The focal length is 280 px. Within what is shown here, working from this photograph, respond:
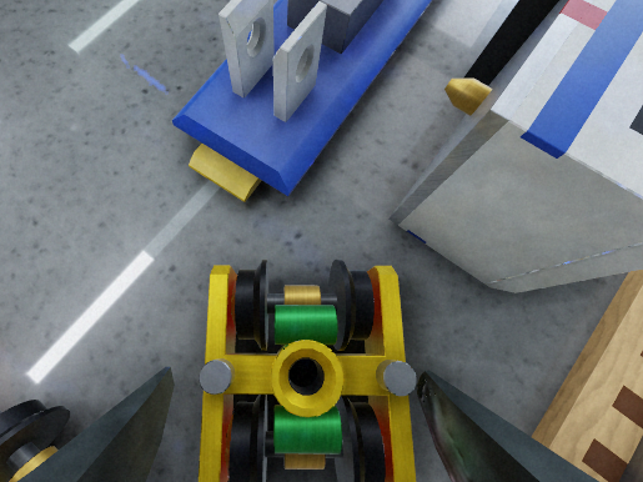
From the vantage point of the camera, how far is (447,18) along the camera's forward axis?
175 millimetres

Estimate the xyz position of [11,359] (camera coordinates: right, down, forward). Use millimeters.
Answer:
(-121, 46, 85)

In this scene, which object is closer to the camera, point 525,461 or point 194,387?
point 525,461

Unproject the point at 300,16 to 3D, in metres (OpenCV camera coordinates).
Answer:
(-0.013, -0.090, 0.131)

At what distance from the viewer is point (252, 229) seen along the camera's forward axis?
0.12 meters

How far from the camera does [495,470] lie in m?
0.06

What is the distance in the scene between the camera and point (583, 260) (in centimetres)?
9.2

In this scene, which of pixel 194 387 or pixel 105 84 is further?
pixel 105 84

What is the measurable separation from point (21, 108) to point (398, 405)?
203 millimetres

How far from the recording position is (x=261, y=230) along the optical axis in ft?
0.39

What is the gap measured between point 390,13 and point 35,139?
0.559 feet

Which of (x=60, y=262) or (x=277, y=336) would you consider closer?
(x=277, y=336)

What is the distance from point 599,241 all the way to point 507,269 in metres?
0.03

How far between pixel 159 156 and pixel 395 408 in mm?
136

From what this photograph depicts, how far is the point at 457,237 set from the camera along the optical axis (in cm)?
11.4

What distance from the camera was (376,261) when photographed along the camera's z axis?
0.12 meters

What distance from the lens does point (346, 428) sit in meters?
0.08
